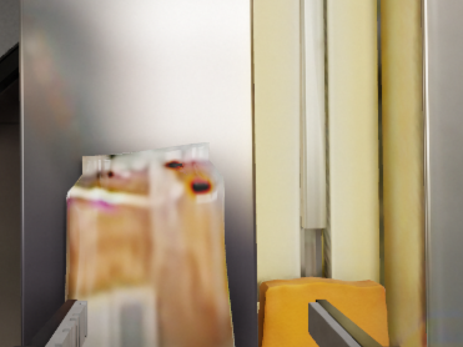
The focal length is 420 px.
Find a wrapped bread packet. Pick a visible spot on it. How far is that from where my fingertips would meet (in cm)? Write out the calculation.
Where the fingertips would meet: pixel (196, 317), depth ~ 14.8 cm
Wrapped bread packet: pixel (115, 217), depth ~ 18.4 cm
Forward = object depth - fingertip depth = 18.4 - 14.8 = 3.6 cm
Right of the fingertips ~ -3.3 cm
Down from the fingertips ~ -2.9 cm
Straight-line distance = sqrt(forward**2 + right**2 + down**2) = sqrt(3.6**2 + (-3.3)**2 + (-2.9)**2) = 5.7 cm
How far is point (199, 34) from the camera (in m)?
0.212
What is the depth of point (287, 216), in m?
0.251
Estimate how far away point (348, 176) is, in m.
0.255
